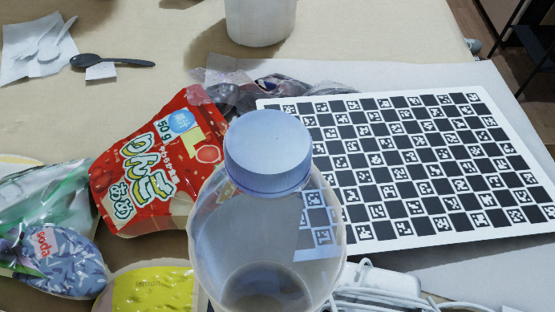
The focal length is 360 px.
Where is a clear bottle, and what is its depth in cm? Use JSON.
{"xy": [276, 284], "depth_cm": 14.4}
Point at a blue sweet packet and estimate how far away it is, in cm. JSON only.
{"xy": [58, 255], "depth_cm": 33.5}
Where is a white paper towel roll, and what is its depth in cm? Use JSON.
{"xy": [254, 13], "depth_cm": 53.2}
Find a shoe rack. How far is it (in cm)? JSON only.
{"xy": [539, 42], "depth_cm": 146.2}
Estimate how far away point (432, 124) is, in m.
0.430
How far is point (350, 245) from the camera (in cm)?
33.5
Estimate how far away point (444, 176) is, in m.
0.387
